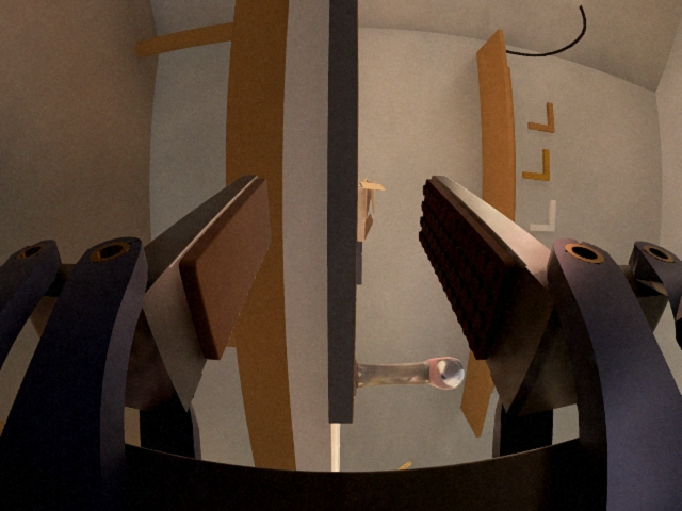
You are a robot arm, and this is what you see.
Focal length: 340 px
Find the depth of the point at 230,210. A rough figure will do. Answer: About 3 inches
Would you say the point at 491,244 lies more than 1 inch from where the camera is? Reply YES or NO. Answer: YES
Can you tell how far the point at 68,332 is from the camera? A rough figure will do. Answer: About 1 inch
distance from camera to the point at 483,315? A rough figure will do. Answer: About 2 inches
